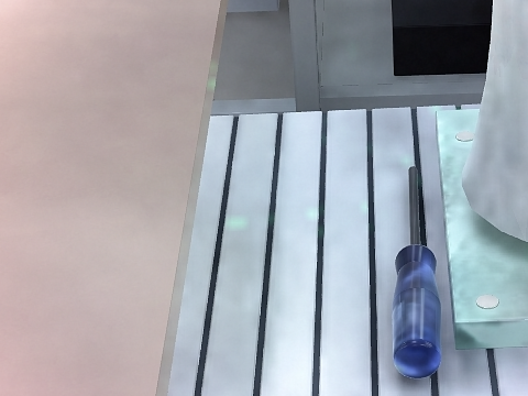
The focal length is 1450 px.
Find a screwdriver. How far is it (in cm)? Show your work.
Position in the image: (419, 272)
Endpoints: (396, 272), (435, 272)
Size in the image = 435 - 396 = 39 px
True size ≈ 2.1 cm
Depth = focal length · true size / size in the image = 1450 · 2.1 / 39 = 78.1 cm
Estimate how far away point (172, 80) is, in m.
0.693
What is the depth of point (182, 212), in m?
0.594
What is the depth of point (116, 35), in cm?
73.8
